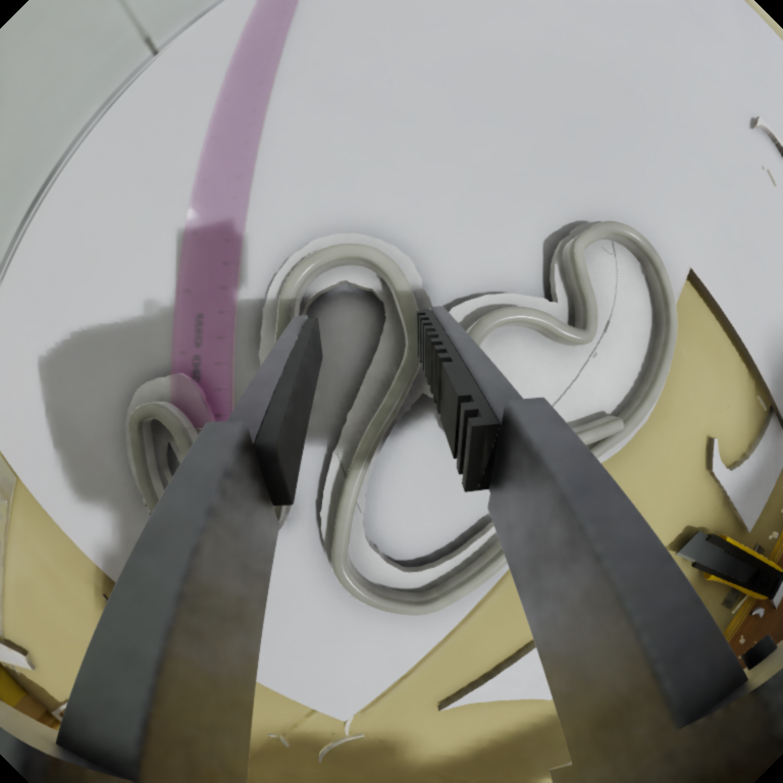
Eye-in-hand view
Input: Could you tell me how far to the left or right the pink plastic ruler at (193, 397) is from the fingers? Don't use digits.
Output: left by seventy millimetres
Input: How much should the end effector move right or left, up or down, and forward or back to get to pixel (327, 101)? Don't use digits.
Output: left by seventeen millimetres, up by eighty-eight millimetres and forward by ninety-five millimetres
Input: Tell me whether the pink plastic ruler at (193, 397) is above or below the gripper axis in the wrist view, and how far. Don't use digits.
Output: down by thirty-two millimetres
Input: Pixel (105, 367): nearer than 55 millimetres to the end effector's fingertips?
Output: no
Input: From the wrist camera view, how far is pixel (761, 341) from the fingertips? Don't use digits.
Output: two hundred forty-three millimetres
